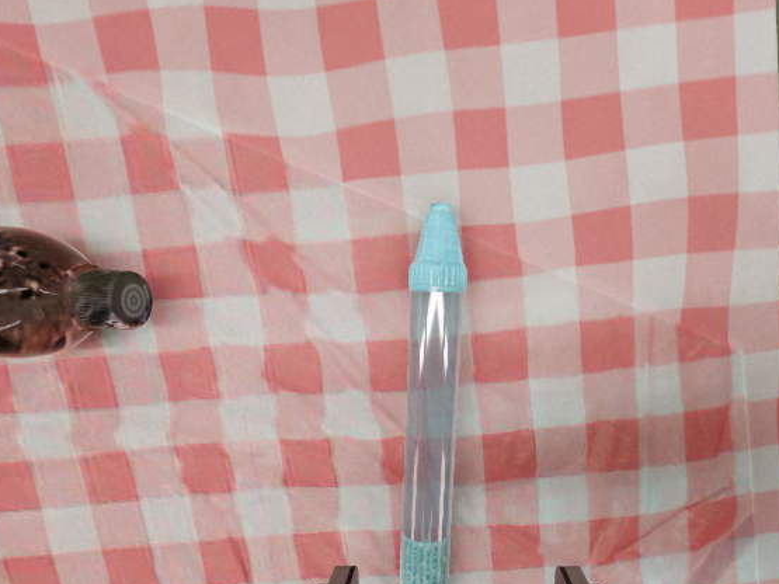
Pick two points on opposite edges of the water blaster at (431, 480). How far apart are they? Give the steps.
Real size ≈ 2.7 cm
Endpoints: (404, 479), (453, 481)
Apparent size = √((453 − 404)² + (481 − 479)²) = 49 px
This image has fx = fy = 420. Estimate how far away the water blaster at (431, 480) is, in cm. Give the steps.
Distance from the camera = focal length × real size / apparent size = 420 × 2.7 / 49 = 23.1 cm
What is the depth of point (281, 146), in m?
0.228
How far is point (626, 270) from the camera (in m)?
0.236
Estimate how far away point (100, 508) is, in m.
0.258
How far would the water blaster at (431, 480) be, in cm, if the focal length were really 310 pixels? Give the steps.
Distance from the camera = focal length × real size / apparent size = 310 × 2.7 / 49 = 17.1 cm
